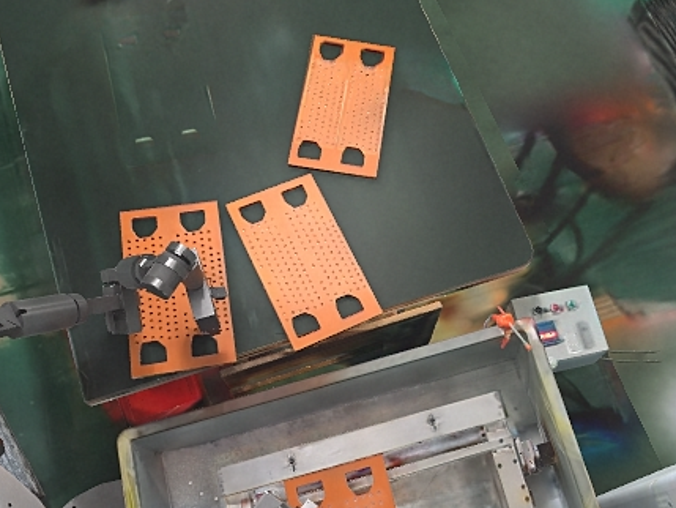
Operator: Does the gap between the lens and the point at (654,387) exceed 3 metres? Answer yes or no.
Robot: no
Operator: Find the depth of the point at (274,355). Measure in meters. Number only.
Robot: 1.79
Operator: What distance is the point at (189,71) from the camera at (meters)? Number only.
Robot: 2.14
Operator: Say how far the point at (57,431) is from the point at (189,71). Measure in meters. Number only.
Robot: 1.27
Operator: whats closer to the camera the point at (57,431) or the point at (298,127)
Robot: point at (298,127)
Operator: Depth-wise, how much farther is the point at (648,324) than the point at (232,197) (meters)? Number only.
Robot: 0.65
